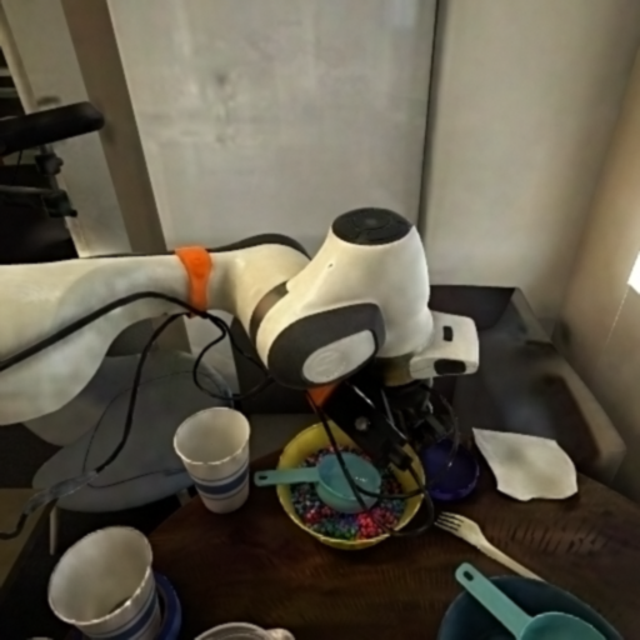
Prompt: camera to the white napkin located at (516, 454) distance pls
Use millimetres. Answer in JSON.
Response: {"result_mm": 645}

Prompt: Is the distance from the camera to the teal measuring cup located at (499, 606) smaller than the distance from the camera to the white fork located at (473, 531)? Answer in JSON.
Response: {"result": true}

Prompt: Tell me the distance from the camera to the paper cup located at (108, 558). Use millimetres. Answer in JSON.
Response: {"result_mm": 471}

Prompt: Which is further off, point (113, 473) or point (325, 388)? Answer in JSON.
Response: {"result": "point (113, 473)"}

Prompt: Camera distance of point (596, 234)? Use millimetres. Answer in JSON.
Response: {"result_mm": 1596}

Prompt: From where the camera sits, does point (44, 360) lie nearer than point (229, 594)? Answer in JSON.
Response: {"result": true}

